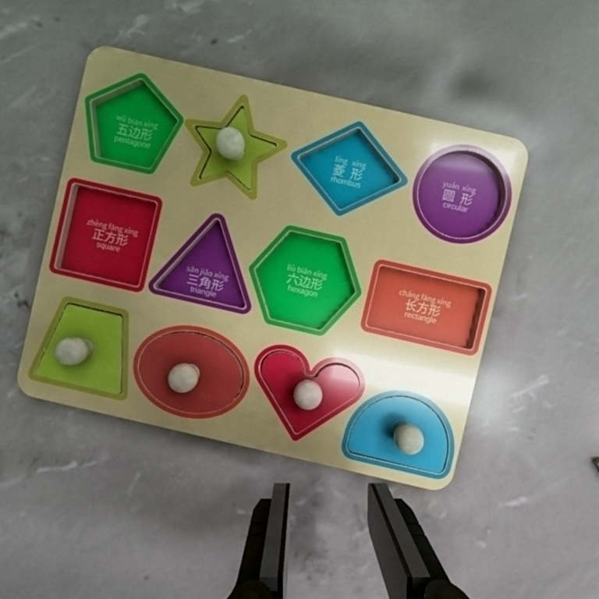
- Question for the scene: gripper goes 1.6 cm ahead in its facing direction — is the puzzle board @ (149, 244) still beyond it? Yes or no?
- Yes.
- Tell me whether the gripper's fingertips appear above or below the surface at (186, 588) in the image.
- The gripper's fingertips appear above the surface at (186, 588) in the image.
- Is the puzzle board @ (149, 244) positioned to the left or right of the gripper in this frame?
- From the hand's current position, the puzzle board @ (149, 244) is to the left.
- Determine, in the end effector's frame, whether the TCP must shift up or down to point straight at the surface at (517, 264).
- In gripper coordinates, pointing straight at the surface at (517, 264) requires the gripper to move up.
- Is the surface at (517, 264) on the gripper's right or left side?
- Relative to the end effector, the surface at (517, 264) falls on the right.
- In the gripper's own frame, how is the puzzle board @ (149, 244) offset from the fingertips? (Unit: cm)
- The TCP reaches the puzzle board @ (149, 244) after a tool-frame translation of 8.8 cm to the left, 11.2 cm up and 3.2 cm forward.
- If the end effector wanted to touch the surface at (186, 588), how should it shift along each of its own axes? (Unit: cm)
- The TCP reaches the surface at (186, 588) after a tool-frame translation of 7.3 cm to the left, 6.8 cm down and 3.0 cm forward.
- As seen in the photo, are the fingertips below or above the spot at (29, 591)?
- The fingertips appear above the spot at (29, 591) in the photo.
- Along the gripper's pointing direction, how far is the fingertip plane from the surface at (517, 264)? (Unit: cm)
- For the fingertips to be even with the surface at (517, 264), the arm must advance 3.6 cm.
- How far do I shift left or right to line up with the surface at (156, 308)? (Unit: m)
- The left-right offset of the surface at (156, 308) with respect to the end effector is 0.084 m to the left.
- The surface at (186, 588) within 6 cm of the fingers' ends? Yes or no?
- No.
